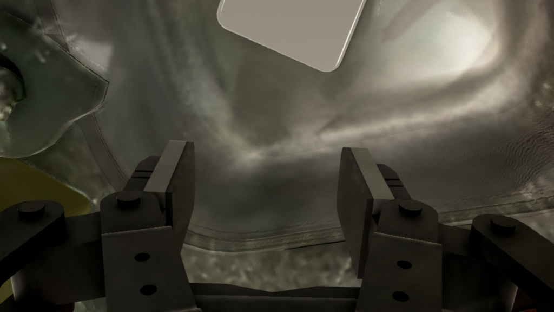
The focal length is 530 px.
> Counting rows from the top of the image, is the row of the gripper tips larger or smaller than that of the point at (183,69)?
Larger
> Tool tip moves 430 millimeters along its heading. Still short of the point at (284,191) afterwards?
No
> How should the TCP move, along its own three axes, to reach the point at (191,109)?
Left by 61 millimeters; down by 65 millimeters; forward by 283 millimeters
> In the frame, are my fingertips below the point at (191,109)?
Yes
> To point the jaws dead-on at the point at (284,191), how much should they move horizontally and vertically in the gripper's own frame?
Right by 14 millimeters; down by 111 millimeters
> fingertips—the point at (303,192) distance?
237 millimeters
